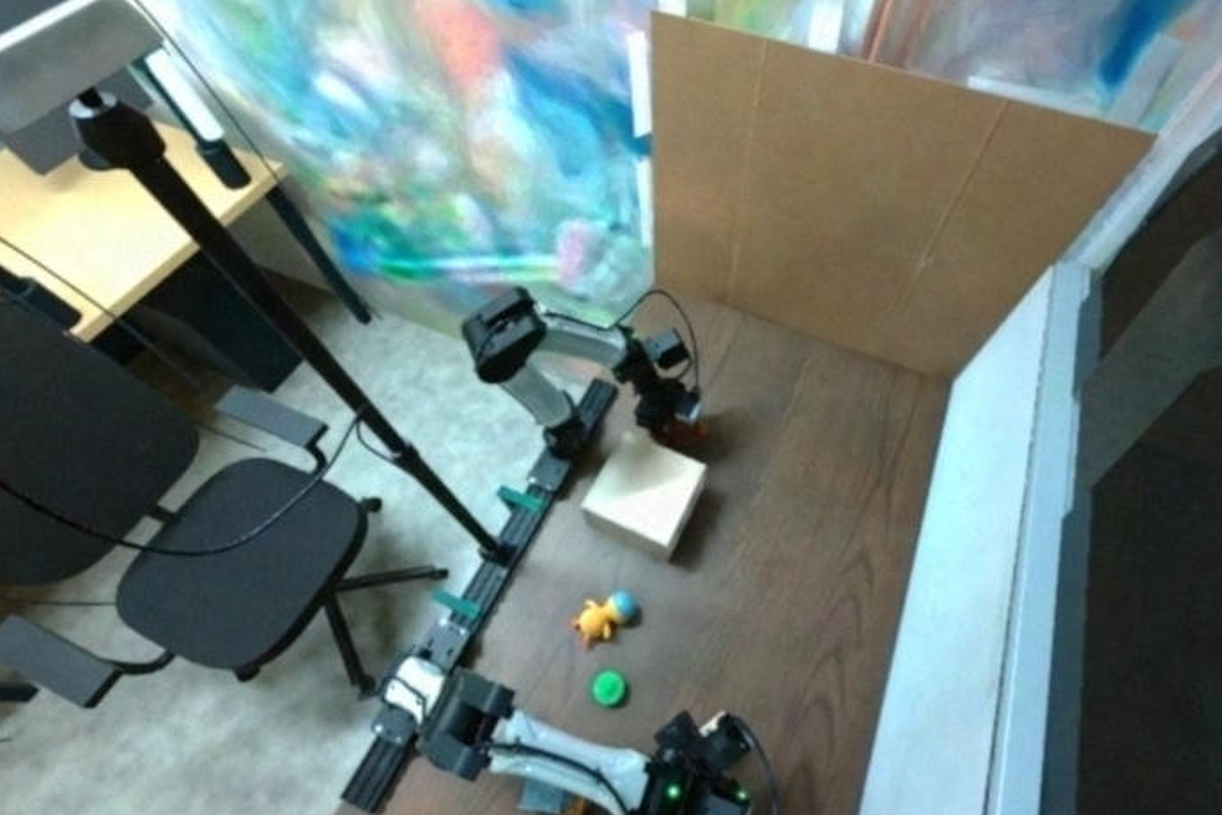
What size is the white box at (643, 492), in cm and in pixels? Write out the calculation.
Real size ≈ 20.3 cm
Opposite edges: (621, 540), (664, 448)
Size in the image = √((664 − 621)² + (540 − 448)²) = 102 px
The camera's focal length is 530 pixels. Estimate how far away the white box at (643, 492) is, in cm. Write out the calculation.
Distance from the camera = focal length × real size ÷ size in the image = 530 × 20.3 ÷ 102 = 105.5 cm
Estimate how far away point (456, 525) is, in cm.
186.0
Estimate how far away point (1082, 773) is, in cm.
52.6
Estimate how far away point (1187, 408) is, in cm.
57.3
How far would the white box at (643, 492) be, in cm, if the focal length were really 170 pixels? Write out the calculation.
Distance from the camera = focal length × real size ÷ size in the image = 170 × 20.3 ÷ 102 = 33.8 cm
